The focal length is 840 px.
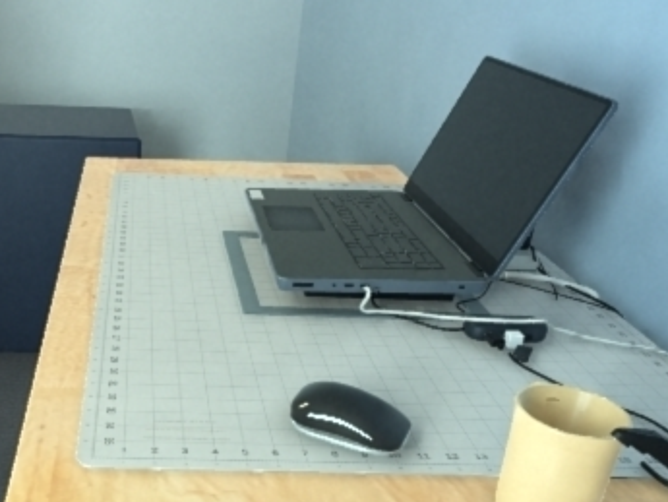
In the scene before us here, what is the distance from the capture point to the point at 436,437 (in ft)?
2.468

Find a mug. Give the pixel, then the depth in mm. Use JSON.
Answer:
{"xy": [560, 442], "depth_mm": 598}

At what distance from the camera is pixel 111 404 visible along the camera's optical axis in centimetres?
72.6

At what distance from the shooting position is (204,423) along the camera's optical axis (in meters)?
0.717

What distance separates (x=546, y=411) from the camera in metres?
0.668

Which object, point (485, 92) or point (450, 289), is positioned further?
point (485, 92)

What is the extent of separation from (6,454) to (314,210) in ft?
3.614

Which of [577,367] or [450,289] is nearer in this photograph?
[577,367]

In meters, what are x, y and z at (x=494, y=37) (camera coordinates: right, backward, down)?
(0.263, -1.556, -0.354)

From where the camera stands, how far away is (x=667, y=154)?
107.9 centimetres

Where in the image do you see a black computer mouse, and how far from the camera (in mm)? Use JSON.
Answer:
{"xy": [310, 413], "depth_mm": 714}

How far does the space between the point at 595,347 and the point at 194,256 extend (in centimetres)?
50.2

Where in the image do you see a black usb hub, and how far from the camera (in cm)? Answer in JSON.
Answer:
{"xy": [494, 334], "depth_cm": 95.4}

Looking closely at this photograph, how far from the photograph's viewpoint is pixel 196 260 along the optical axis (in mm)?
1106

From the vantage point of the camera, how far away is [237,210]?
1347 millimetres

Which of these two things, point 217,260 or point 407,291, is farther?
point 217,260

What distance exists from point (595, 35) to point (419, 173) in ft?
0.946

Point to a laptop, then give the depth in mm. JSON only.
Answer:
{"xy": [498, 190], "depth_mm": 1096}

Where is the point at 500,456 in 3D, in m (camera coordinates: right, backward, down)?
(0.141, -0.736, 0.178)

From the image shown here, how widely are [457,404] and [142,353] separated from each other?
31.4 cm

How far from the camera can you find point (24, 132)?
7.148ft
